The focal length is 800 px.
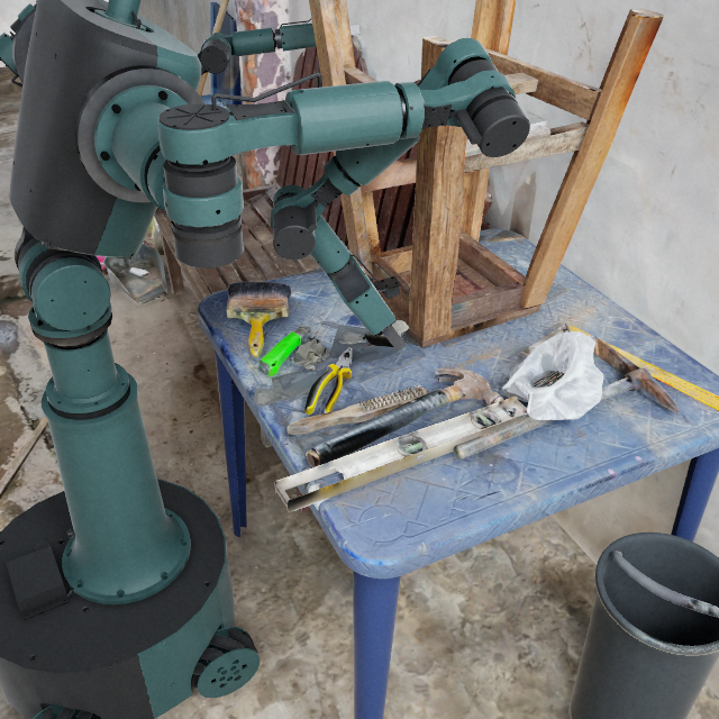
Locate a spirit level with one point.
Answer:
[371, 467]

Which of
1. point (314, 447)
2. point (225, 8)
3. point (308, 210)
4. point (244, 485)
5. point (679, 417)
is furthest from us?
point (225, 8)

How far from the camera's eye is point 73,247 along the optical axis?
42.98 inches

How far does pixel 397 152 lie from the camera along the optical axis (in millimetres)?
965

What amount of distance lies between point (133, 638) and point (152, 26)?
1.036 metres

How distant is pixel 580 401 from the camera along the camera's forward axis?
127.9 cm

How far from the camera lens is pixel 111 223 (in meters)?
1.080

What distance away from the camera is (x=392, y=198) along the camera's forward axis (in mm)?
2195

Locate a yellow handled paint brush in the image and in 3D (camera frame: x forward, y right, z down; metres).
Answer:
(269, 297), at (1.576, -0.179, -0.123)

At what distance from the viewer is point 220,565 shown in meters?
1.583

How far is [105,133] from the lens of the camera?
0.940 m

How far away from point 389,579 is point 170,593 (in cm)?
58.0

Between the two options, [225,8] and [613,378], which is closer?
[613,378]

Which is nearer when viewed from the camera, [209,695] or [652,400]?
[652,400]

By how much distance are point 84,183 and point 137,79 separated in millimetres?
165

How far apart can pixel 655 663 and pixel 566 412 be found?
17.24 inches

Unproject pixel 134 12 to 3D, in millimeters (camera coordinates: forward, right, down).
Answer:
(1066, -301, -463)

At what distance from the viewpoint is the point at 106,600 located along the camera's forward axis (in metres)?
1.501

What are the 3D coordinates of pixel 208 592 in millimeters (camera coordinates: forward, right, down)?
(1531, -290, 447)

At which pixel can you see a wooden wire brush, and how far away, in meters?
[340, 415], 1.297 meters
